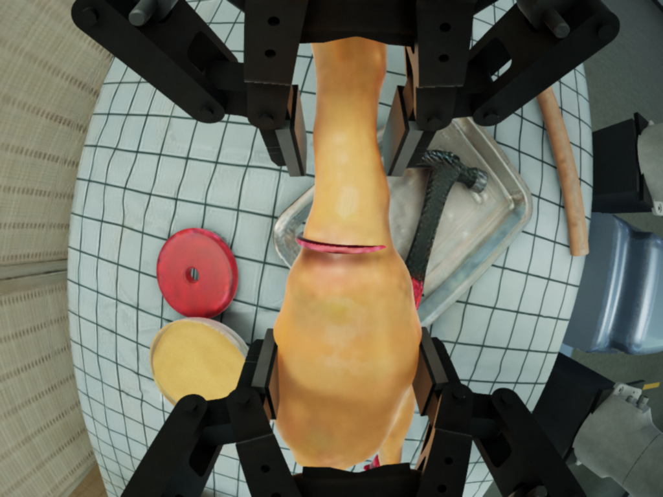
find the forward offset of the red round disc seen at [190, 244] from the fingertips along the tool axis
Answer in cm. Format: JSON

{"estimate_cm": 14.9}

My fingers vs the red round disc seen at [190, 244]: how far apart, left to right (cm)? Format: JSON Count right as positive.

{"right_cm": -15.1}

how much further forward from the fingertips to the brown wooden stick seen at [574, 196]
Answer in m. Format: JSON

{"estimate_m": 0.165}

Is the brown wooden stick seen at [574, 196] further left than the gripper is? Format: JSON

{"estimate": false}

